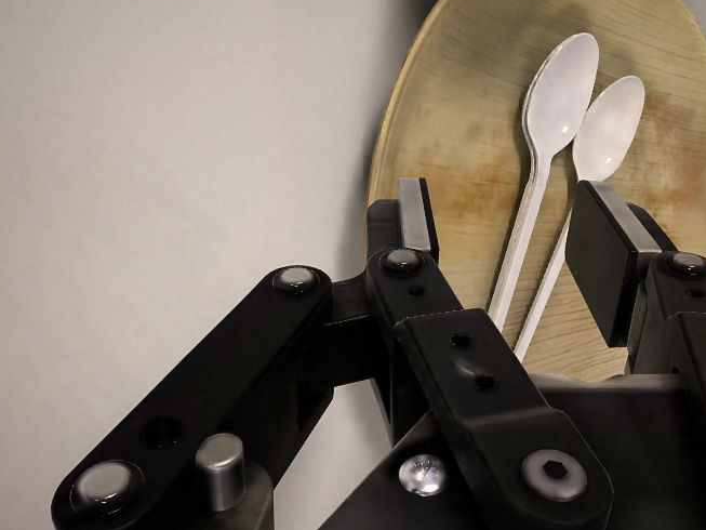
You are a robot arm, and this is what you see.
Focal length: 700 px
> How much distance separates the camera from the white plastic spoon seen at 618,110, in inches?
13.2 inches
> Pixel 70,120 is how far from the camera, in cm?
20.2 centimeters
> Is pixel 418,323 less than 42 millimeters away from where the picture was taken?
nope
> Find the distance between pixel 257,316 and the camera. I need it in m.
0.107 meters
